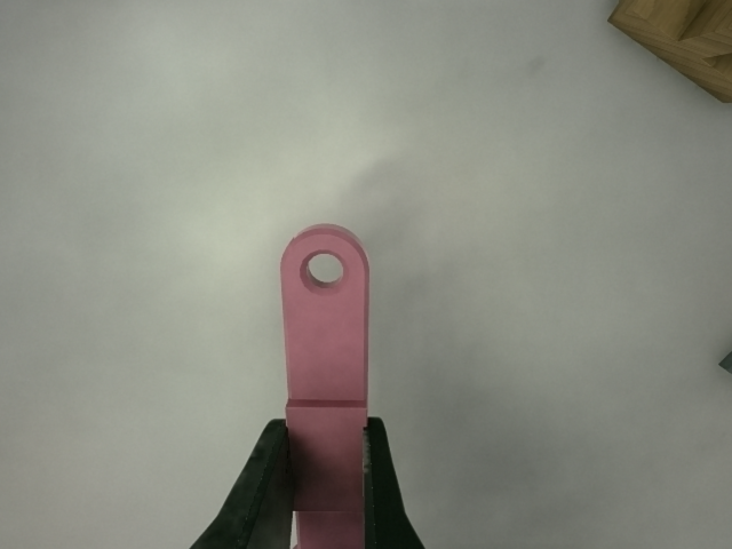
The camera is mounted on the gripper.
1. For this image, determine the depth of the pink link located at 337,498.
10 cm.
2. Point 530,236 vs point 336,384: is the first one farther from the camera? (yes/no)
Yes.
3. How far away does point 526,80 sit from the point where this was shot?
12 cm.
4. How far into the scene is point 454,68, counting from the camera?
12 cm.
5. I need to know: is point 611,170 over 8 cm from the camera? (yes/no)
Yes.
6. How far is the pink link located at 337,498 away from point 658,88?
14 cm.
